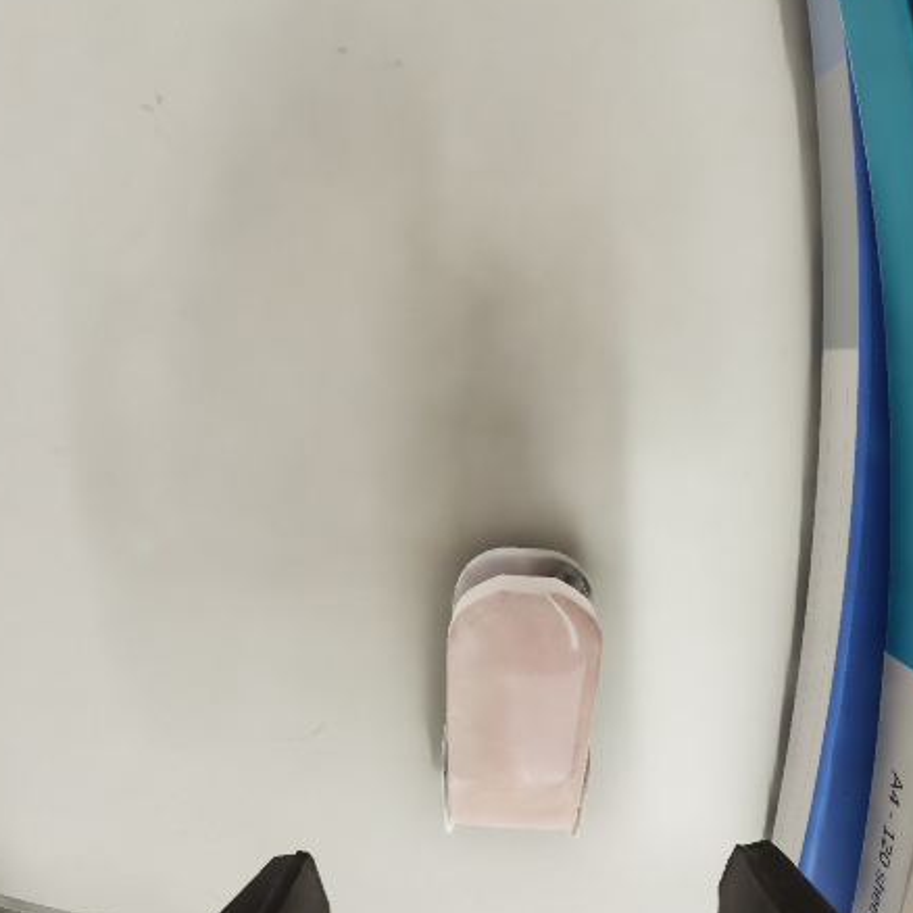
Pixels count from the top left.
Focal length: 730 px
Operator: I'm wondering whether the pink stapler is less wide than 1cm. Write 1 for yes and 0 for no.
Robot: 0
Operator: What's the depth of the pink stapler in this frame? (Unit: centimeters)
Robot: 11.4cm, roughly.
